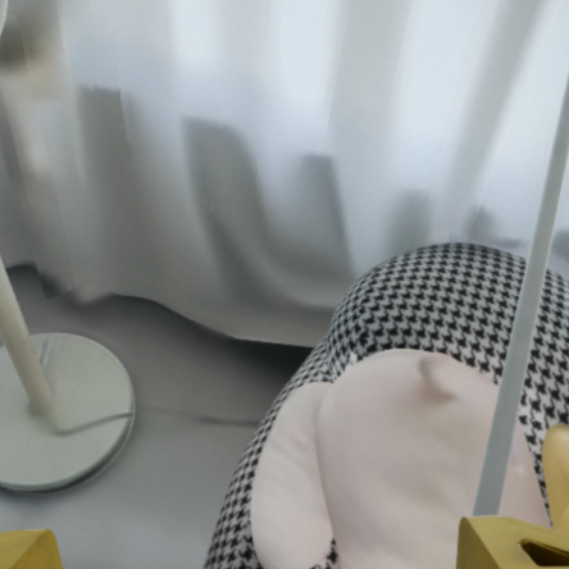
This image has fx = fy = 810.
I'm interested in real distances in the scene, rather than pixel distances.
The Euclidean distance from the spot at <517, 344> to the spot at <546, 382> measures 64 cm.
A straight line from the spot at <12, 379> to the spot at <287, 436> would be 81 cm long.
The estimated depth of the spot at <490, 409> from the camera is 82 cm.
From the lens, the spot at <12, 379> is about 149 cm away.
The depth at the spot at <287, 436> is 86 cm.
